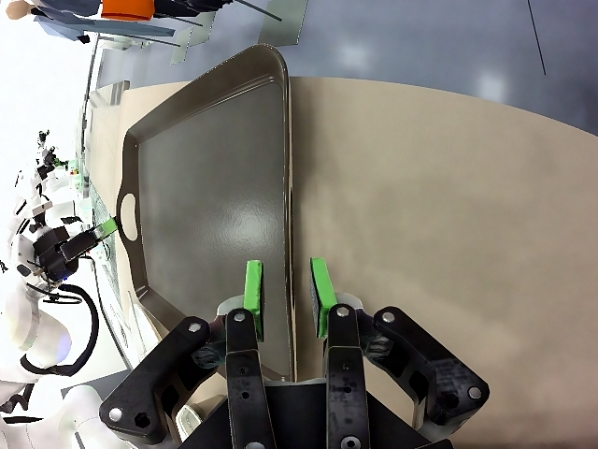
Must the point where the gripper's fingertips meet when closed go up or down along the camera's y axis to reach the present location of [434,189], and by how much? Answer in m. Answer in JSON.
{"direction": "up", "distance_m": 0.046}

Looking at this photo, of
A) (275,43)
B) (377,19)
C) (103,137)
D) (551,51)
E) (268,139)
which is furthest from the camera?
(275,43)

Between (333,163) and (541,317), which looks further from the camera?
(333,163)

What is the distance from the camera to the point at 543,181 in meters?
0.10

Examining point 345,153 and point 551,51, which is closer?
point 345,153

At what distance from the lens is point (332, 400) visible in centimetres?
7.3

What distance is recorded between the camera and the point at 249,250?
0.23 metres

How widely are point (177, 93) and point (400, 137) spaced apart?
232 millimetres

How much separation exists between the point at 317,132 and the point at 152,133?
29.4 cm

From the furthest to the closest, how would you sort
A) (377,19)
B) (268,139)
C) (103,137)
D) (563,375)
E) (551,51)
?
(103,137), (377,19), (551,51), (268,139), (563,375)

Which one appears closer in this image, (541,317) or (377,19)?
(541,317)

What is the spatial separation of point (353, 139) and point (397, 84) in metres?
0.04

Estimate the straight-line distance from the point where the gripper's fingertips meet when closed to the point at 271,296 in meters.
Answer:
0.07

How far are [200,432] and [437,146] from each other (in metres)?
0.16

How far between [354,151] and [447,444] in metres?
0.15

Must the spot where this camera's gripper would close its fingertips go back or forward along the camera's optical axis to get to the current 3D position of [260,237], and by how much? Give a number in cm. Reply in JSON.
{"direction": "forward", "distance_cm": 6.7}

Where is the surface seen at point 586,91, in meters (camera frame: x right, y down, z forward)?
(0.941, -0.436, 0.505)

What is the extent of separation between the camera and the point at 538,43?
57.6 centimetres

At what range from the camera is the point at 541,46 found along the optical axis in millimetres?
576

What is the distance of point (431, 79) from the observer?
884 millimetres

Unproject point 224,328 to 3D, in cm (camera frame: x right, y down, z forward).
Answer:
(-3.1, 4.3, 11.0)

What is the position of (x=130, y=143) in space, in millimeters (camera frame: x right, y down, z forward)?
(-285, -137, 408)

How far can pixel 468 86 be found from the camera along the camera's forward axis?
2.615 feet

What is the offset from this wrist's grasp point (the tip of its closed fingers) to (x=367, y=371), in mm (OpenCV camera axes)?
(54, 73, 17)

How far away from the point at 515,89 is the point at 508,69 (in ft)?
0.25

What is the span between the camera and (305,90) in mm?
182

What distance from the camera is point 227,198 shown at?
9.74 inches
